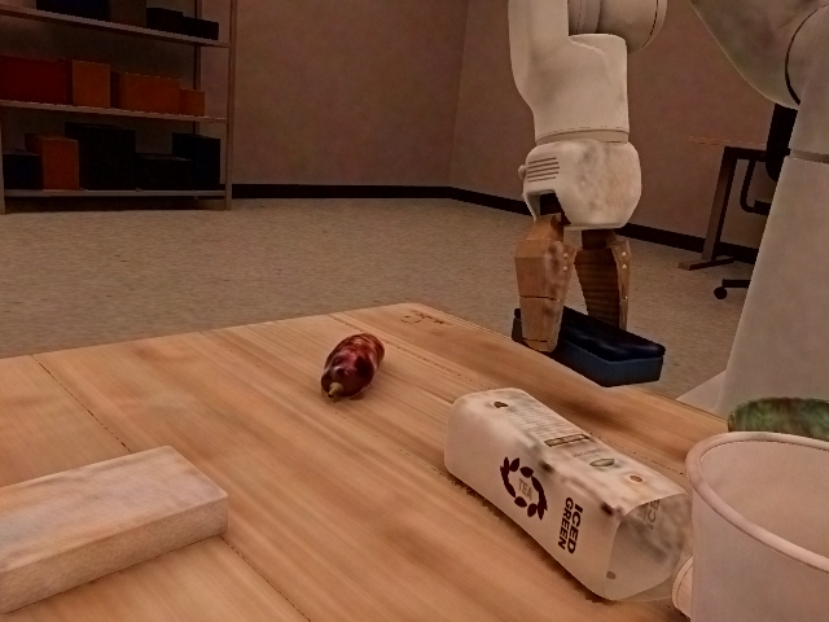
Prompt: Please tell me the depth of the white bottle near (640, 518) as seen from the camera. Reply in plain English.
Response: About 35.6 cm from the camera.

Prompt: Depth reading at the pale flat box near (119, 500)? Reply in plain English.
Response: Its depth is about 37.5 cm.

Prompt: In the real world, how wide is the white bottle near (640, 518)? Reply in plain English.
Response: Around 7.1 cm, I'd say.

Prompt: Straight-line distance, the pale flat box near (119, 500) to the white bottle near (640, 518)? Reply in plain English.
Response: 27.2 cm

